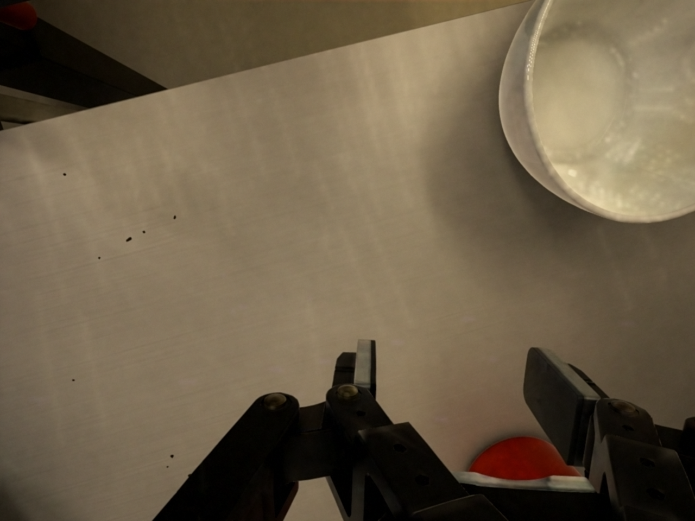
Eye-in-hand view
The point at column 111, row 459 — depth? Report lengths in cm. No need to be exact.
roughly 28 cm
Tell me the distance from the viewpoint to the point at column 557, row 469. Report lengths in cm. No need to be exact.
roughly 28 cm
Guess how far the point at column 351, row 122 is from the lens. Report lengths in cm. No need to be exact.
roughly 25 cm
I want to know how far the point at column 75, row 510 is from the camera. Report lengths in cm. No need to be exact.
roughly 28 cm
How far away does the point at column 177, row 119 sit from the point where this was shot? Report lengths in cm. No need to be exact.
roughly 24 cm
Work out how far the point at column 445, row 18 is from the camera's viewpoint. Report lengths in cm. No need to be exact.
roughly 110 cm
